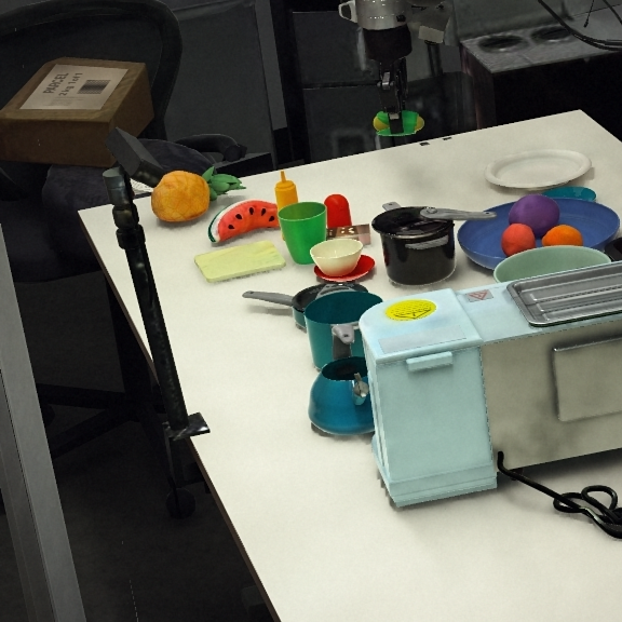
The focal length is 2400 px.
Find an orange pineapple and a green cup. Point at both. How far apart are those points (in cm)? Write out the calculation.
Orange pineapple: at (168, 195), depth ≈ 392.5 cm
Green cup: at (299, 235), depth ≈ 370.3 cm
Gap in the image plane ≈ 23.6 cm
Depth gap = 392.5 − 370.3 = 22.2 cm
Total distance = √(gap in the image plane² + depth gap²) = √(23.6² + 22.2²) = 32.4 cm
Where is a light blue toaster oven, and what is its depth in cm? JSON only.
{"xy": [501, 387], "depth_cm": 291.9}
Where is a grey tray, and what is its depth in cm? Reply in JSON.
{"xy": [549, 303], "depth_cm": 298.4}
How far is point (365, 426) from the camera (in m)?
3.151
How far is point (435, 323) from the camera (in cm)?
294.9
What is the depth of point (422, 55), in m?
5.574
